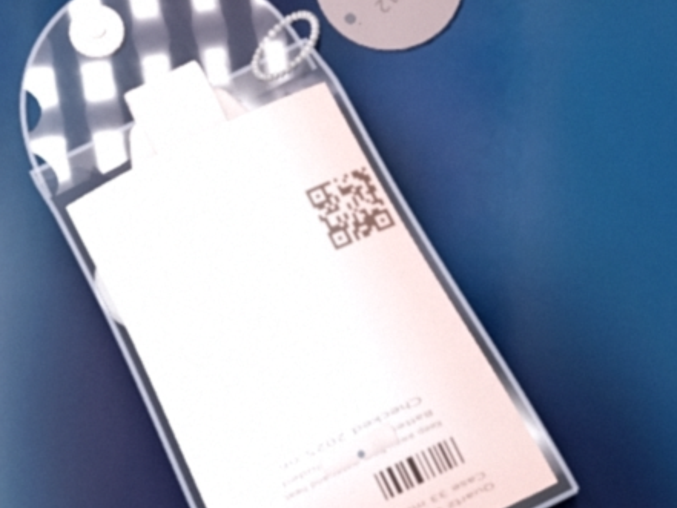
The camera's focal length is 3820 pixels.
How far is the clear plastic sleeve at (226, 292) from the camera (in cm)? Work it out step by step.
True size ~ 6.4 cm
Endpoints: (119, 346), (406, 203)
Size in pixels = sqrt((406 - 119)**2 + (346 - 203)**2) = 321 px
Distance from the camera = focal length * true size / size in pixels = 3820 * 6.4 / 321 = 76.2 cm
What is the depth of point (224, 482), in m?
0.743
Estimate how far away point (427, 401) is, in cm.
74.2
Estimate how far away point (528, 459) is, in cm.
74.1
